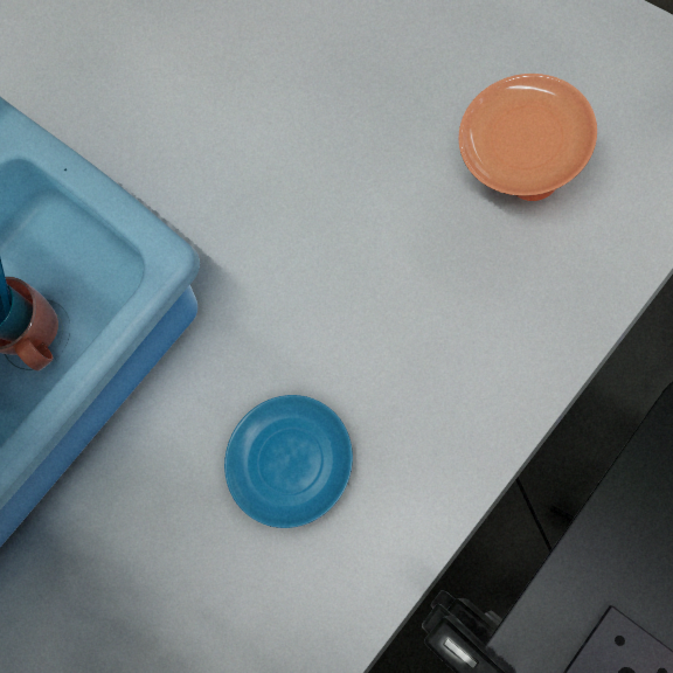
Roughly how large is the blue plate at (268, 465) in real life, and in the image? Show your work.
Actual span ≈ 9.9 cm
Edges: (240, 509), (336, 413)
Span in pixels = √((336 − 240)² + (509 − 413)²) = 136 px
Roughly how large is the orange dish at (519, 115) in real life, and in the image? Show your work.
Actual span ≈ 9.8 cm
Edges: (459, 134), (597, 134)
Span in pixels = 597 − 459 = 138 px
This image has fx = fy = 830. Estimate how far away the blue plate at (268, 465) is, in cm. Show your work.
Depth = focal length × actual span ÷ span in pixels = 830 × 9.9 ÷ 136 = 60.4 cm
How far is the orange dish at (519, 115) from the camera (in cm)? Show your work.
Depth = focal length × actual span ÷ span in pixels = 830 × 9.8 ÷ 138 = 58.9 cm
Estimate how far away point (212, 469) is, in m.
0.638
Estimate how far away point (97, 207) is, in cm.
60.7
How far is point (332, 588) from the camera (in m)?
0.596
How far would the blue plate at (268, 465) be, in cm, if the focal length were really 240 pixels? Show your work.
Depth = focal length × actual span ÷ span in pixels = 240 × 9.9 ÷ 136 = 17.5 cm
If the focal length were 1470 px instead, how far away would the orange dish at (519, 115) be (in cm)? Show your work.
Depth = focal length × actual span ÷ span in pixels = 1470 × 9.8 ÷ 138 = 104.4 cm
